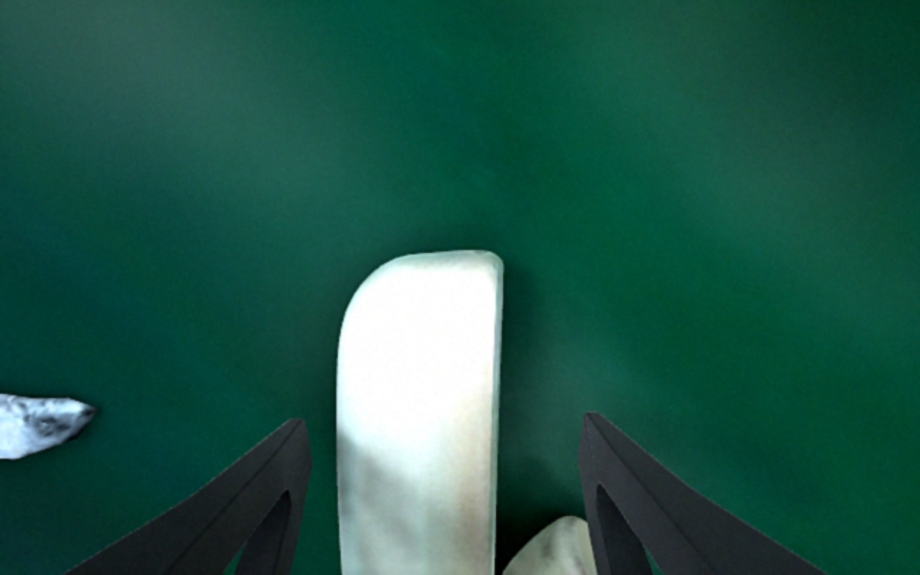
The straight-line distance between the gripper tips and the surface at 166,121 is 10.3 cm.
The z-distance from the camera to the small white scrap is 13.4 cm.
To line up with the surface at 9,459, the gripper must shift left.
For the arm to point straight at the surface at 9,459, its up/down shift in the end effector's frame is 2.6 cm down.
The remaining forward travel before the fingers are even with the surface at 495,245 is 3.8 cm.
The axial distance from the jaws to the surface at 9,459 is 1.8 cm.
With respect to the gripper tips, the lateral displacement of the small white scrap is 10.7 cm left.
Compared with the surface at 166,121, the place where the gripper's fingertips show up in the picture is lower.
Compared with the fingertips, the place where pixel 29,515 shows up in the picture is lower.
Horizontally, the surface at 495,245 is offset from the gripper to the right.
